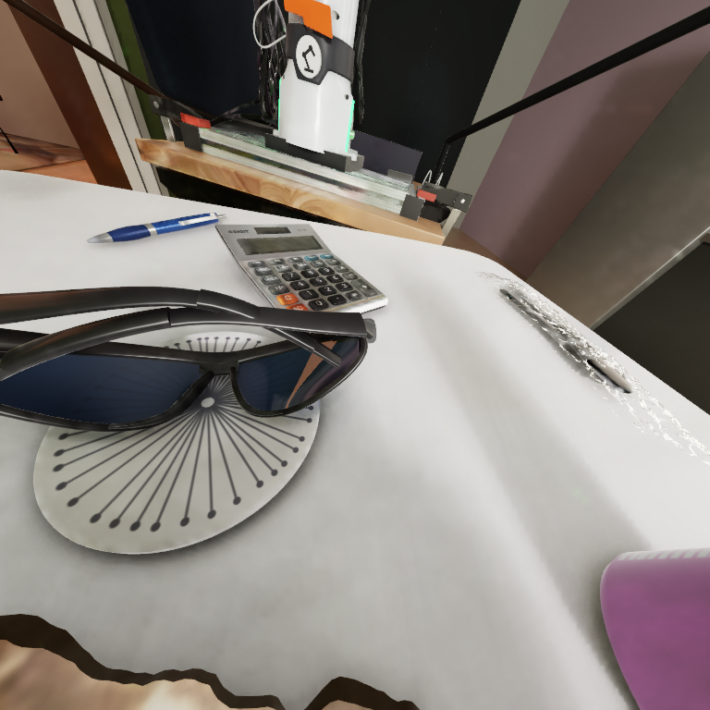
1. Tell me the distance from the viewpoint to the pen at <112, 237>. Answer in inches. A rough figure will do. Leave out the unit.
7
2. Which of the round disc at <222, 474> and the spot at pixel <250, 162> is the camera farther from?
spot at pixel <250, 162>
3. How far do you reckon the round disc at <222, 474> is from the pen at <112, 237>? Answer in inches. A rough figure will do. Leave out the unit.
10
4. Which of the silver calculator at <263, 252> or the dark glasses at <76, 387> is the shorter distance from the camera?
dark glasses
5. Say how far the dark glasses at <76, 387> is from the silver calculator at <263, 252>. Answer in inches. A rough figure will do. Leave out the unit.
6
